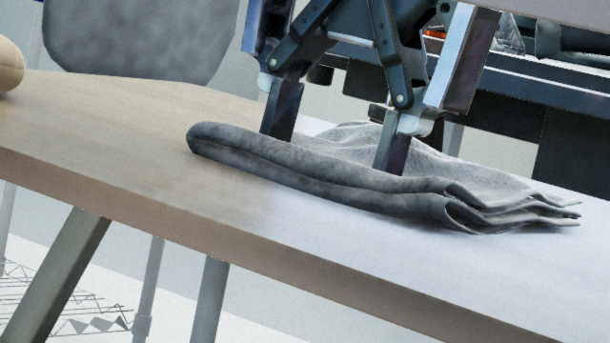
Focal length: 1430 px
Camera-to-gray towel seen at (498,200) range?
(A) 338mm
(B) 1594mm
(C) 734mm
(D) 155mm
C

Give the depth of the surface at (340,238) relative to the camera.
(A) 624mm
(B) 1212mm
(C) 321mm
A

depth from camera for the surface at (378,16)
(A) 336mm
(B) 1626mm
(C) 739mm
C

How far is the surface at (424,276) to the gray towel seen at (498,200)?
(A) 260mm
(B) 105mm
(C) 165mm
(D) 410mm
C

